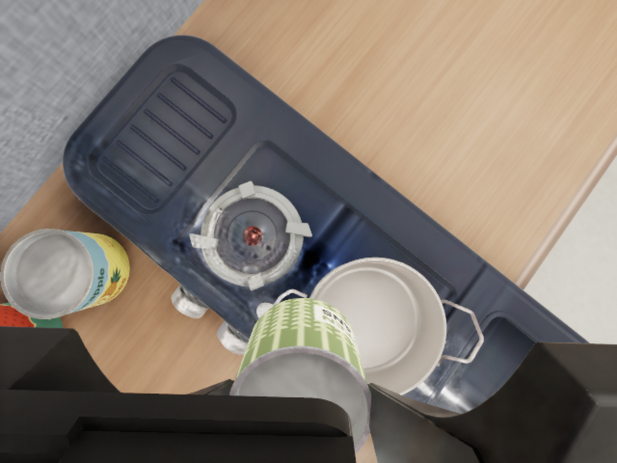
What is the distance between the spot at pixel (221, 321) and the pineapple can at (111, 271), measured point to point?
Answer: Approximately 97 millimetres.
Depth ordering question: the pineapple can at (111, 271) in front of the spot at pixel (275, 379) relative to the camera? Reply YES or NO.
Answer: NO.
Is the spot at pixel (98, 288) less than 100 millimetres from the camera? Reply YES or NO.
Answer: NO.
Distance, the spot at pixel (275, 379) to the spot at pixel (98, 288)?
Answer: Approximately 174 millimetres.
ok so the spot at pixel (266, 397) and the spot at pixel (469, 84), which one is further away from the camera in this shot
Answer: The spot at pixel (469, 84).
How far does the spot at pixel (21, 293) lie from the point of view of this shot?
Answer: Approximately 237 millimetres.
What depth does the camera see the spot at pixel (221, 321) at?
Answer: Approximately 283 millimetres.
